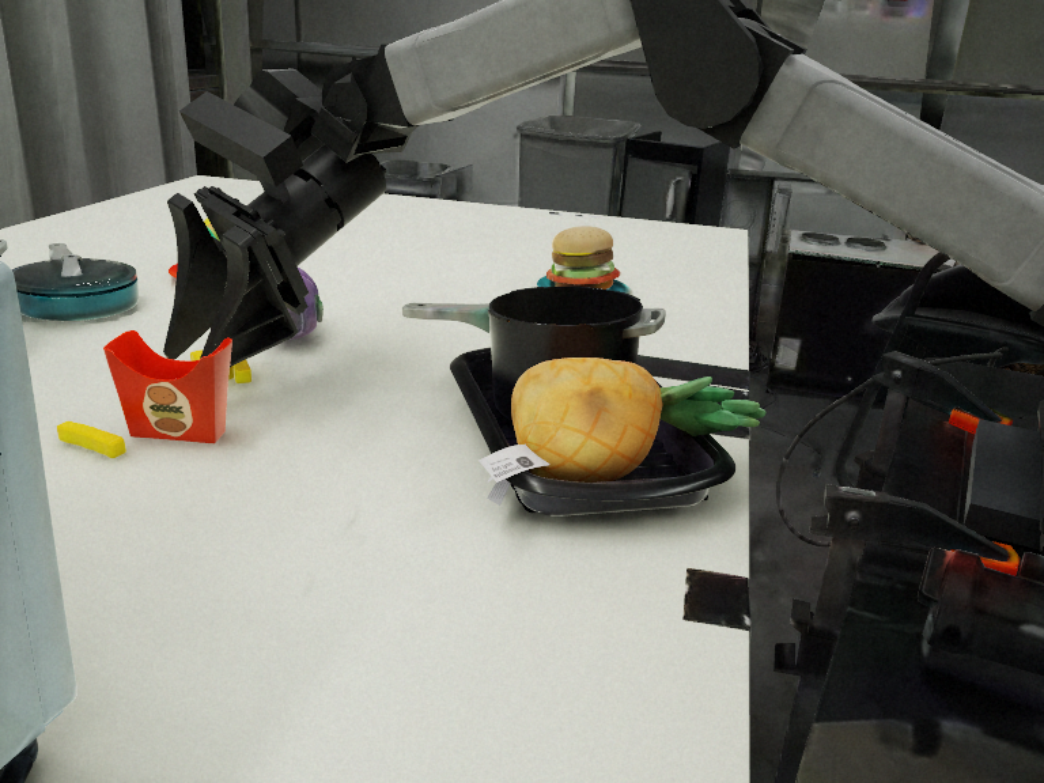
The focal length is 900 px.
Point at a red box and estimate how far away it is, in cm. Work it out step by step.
Position in the image: (161, 381)
Edges: (114, 382), (226, 391)
Size in pixels = √((226 - 114)² + (391 - 382)²) = 112 px
True size ≈ 7.1 cm
Depth = focal length × true size / size in pixels = 900 × 7.1 / 112 = 57.1 cm
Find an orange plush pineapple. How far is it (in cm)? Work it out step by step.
Position in the image: (617, 404)
Edges: (606, 359), (630, 472)
Size in pixels = √((630 - 606)² + (472 - 359)²) = 116 px
True size ≈ 7.3 cm
Depth = focal length × true size / size in pixels = 900 × 7.3 / 116 = 56.6 cm
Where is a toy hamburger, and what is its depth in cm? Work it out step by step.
Position in the image: (601, 238)
Edges: (553, 239), (613, 239)
Size in pixels = 613 - 553 = 60 px
True size ≈ 6.4 cm
Depth = focal length × true size / size in pixels = 900 × 6.4 / 60 = 96.0 cm
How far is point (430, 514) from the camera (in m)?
0.551
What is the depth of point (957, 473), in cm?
63.2
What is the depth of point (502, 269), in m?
1.082
